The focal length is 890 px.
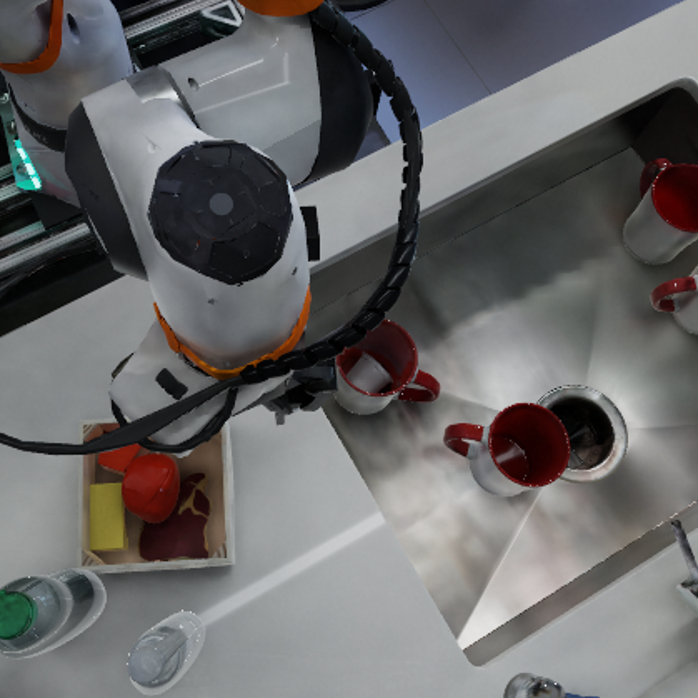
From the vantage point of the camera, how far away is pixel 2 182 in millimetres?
929

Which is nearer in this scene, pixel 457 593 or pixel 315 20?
pixel 315 20

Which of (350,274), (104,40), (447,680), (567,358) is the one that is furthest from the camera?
(567,358)

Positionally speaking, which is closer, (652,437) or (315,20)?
(315,20)

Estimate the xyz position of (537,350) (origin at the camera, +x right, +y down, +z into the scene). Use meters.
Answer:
(0.230, 0.001, 1.099)

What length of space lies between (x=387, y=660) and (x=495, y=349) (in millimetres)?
423

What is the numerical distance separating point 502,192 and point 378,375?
26.3cm

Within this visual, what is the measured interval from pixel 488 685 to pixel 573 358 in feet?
1.426

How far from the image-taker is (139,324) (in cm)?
88.4

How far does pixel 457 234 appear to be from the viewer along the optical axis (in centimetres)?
111.4

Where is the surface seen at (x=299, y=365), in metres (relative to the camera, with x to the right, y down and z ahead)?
(-0.027, 0.009, 0.486)

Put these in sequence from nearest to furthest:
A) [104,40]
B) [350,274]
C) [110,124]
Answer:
[110,124] < [104,40] < [350,274]

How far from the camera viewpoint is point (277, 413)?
2.343 ft

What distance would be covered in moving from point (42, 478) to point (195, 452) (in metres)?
0.146

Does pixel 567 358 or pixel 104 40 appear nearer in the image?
pixel 104 40

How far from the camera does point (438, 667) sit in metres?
0.815

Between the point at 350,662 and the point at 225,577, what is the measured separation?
136 millimetres

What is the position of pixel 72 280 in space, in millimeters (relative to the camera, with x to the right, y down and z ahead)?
(-294, -73, 932)

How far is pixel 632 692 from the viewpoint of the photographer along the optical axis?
82.3 centimetres

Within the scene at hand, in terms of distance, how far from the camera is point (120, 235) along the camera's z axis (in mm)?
468

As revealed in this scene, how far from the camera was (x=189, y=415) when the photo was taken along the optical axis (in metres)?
0.532

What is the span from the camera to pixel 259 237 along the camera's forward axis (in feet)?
1.375

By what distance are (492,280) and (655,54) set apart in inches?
12.59
